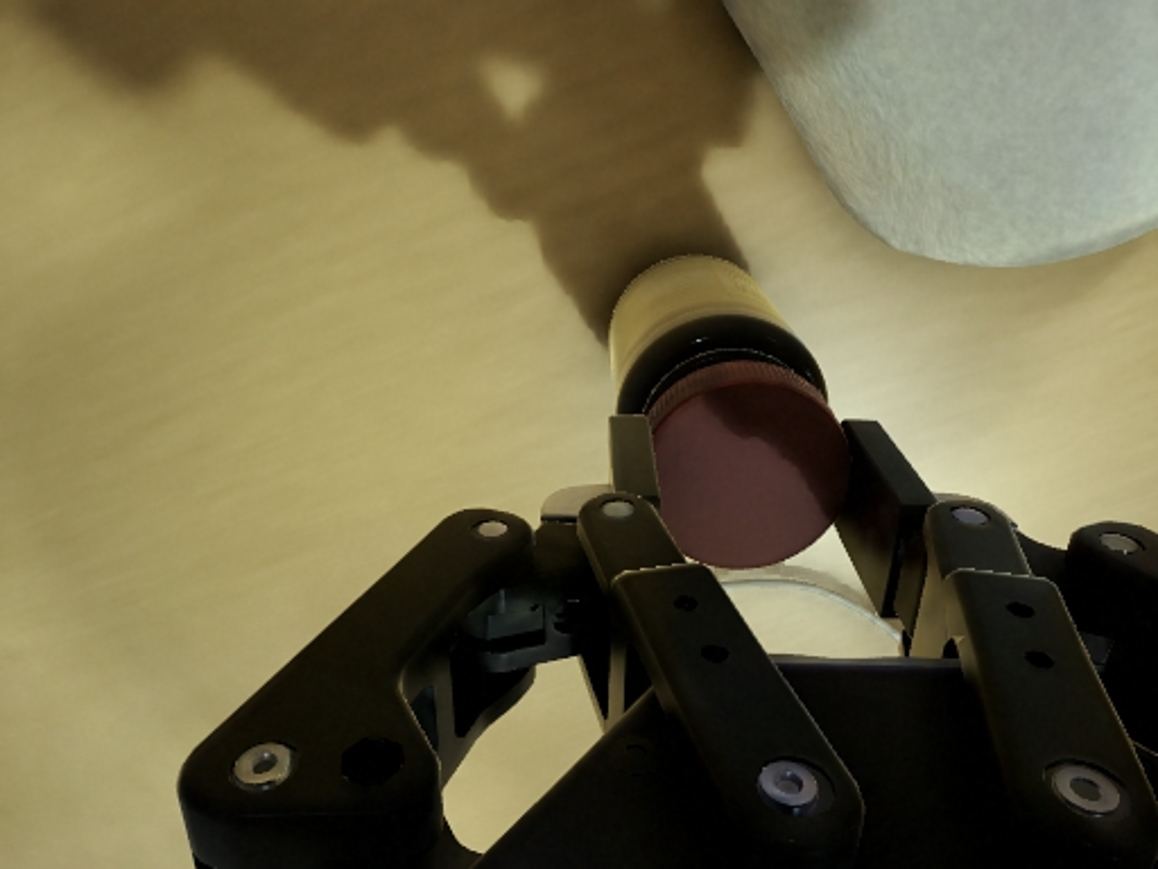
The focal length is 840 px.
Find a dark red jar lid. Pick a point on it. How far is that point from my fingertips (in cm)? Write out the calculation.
Where the fingertips would meet: at (735, 460), depth: about 17.2 cm
Dark red jar lid: at (749, 501), depth: about 16.2 cm
Forward = object depth - fingertip depth = 16.2 - 17.2 = -1.0 cm
Right of the fingertips: about 0.1 cm
Down from the fingertips: about 0.7 cm
Straight-line distance = sqrt(forward^2 + right^2 + down^2) = sqrt((-1.0)^2 + 0.1^2 + 0.7^2) = 1.2 cm
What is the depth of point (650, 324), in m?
0.19
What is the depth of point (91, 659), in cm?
29.7
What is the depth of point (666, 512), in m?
0.16
